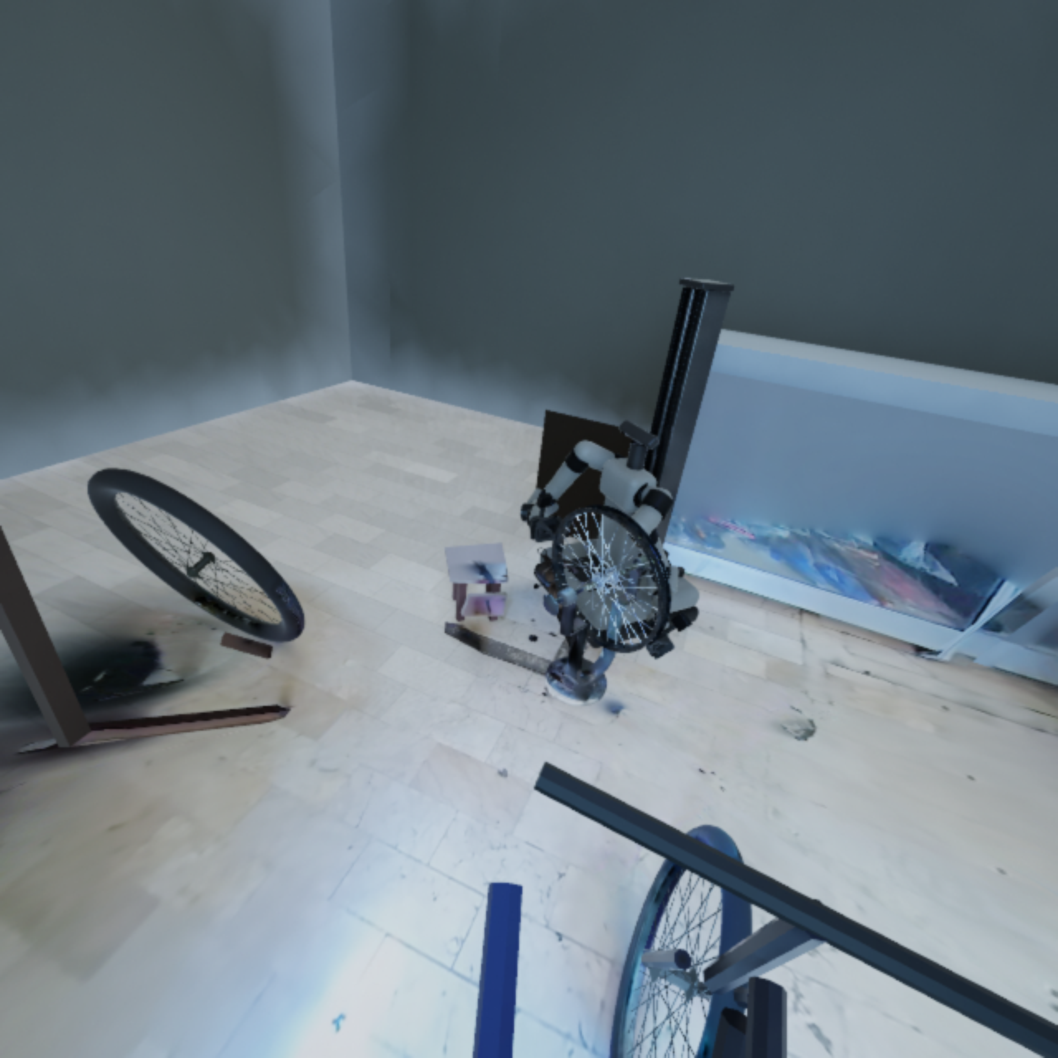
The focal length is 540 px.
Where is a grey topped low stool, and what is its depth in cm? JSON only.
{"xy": [486, 569], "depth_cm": 193.3}
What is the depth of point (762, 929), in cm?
52.4
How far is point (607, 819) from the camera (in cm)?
47.2
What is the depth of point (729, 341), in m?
2.091
